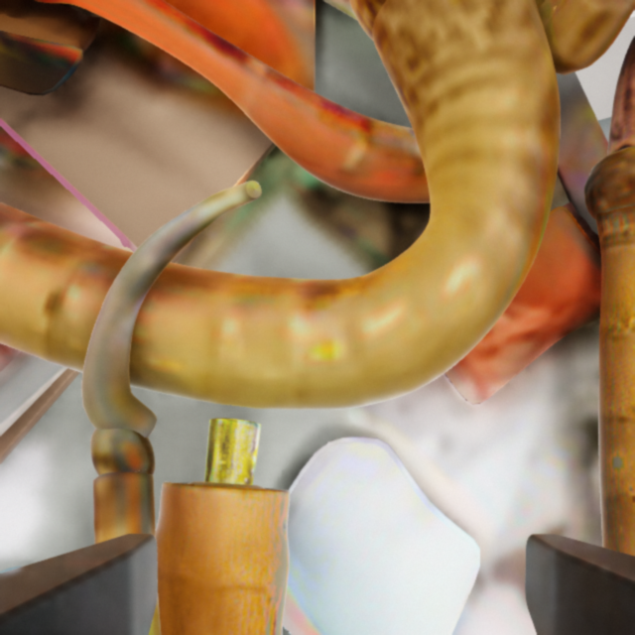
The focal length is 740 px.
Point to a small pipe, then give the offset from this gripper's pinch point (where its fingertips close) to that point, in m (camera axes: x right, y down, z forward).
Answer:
[111,336], offset (-0.055, -0.033, 0.074)

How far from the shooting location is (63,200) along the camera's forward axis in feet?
0.736

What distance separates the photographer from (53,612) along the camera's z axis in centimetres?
7.3

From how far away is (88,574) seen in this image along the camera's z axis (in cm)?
8.2

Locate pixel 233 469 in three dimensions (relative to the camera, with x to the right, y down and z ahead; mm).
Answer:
(-23, 43, 206)

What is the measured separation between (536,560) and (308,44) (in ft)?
0.864

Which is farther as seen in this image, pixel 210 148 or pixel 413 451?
pixel 210 148

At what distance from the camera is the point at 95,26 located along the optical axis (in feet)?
0.984

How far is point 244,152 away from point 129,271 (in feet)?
0.423

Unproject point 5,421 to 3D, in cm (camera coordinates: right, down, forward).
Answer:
(-10.5, 3.5, 24.9)

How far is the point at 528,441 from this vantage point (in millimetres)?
271

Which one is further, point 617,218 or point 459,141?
point 617,218

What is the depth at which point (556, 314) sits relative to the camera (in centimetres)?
27.0

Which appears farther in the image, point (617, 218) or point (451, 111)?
point (617, 218)

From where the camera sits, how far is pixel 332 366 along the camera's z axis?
0.636ft

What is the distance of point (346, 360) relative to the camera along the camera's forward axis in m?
0.194

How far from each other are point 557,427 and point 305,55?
7.23 inches

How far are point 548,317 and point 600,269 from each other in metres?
0.025
